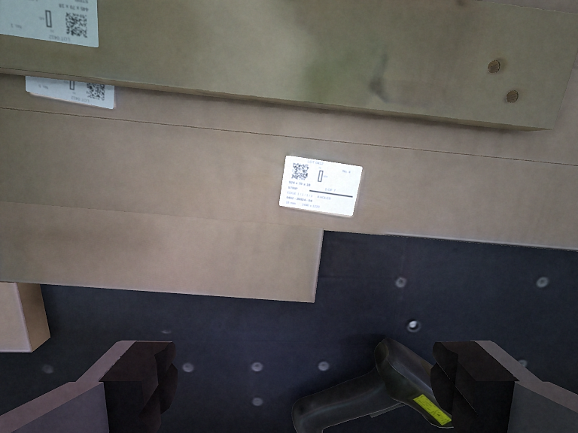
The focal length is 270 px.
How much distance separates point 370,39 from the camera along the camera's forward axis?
17.5 cm

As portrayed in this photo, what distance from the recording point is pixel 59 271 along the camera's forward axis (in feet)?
0.752

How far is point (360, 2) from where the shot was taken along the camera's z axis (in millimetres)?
170

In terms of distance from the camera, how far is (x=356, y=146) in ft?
0.693

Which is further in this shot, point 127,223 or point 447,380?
point 127,223

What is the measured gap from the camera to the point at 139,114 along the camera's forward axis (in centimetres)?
20.1

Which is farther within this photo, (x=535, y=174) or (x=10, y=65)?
(x=535, y=174)

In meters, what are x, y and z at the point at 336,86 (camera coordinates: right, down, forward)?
(0.032, -0.086, 0.181)

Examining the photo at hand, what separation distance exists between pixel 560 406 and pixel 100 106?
0.878 ft

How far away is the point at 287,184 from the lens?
8.53 inches

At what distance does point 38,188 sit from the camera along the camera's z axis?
212 millimetres

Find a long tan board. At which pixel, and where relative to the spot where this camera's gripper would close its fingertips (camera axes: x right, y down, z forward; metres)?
(161, 107), offset (-0.099, -0.122, 0.121)

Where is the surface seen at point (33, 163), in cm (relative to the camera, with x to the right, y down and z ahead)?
(-19.5, -4.1, 20.8)

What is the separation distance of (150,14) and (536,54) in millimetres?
250

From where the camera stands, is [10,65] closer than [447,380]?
No

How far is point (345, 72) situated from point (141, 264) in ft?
0.715

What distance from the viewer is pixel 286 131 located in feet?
0.679

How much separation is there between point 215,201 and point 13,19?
0.537ft

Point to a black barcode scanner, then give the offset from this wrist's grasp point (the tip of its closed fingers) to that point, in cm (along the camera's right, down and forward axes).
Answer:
[389,391], offset (8.7, 11.7, 16.7)
